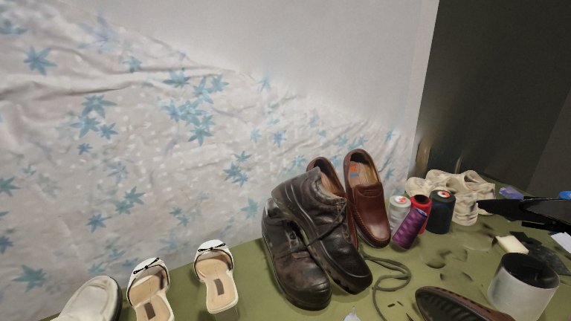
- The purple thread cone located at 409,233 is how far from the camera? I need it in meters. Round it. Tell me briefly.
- Estimated at 0.65 meters.
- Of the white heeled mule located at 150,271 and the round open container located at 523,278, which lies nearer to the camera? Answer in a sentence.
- It looks like the round open container is nearer.
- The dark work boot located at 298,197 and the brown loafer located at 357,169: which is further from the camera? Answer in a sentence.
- The brown loafer is the more distant one.
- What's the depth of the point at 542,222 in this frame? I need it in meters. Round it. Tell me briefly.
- About 0.31 meters.
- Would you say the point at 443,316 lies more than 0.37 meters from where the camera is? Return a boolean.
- true
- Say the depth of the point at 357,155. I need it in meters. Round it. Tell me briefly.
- Approximately 0.82 meters.
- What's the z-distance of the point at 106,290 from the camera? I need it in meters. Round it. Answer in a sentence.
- I'd say 0.56 meters.
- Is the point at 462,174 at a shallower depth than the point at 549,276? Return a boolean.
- false
